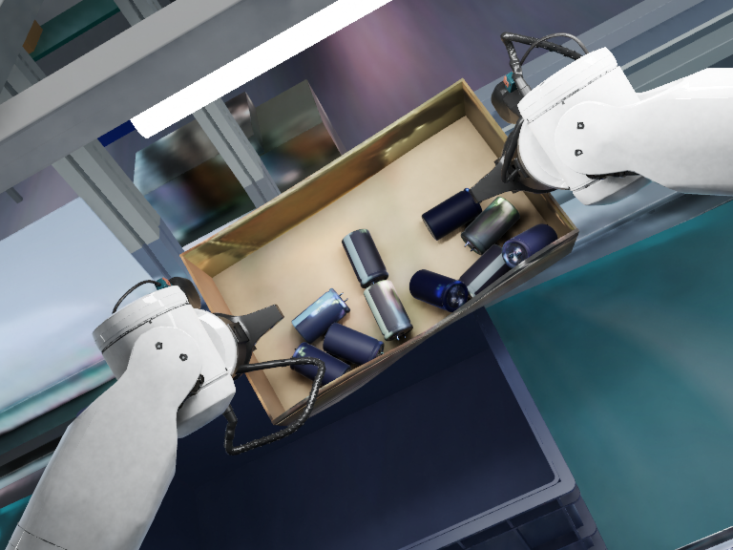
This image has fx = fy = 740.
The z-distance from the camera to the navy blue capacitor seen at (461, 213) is 33.2 inches.
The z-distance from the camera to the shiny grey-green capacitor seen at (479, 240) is 32.7 inches.
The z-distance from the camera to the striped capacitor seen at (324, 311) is 33.0 inches.
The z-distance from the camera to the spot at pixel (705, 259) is 46.1 inches.
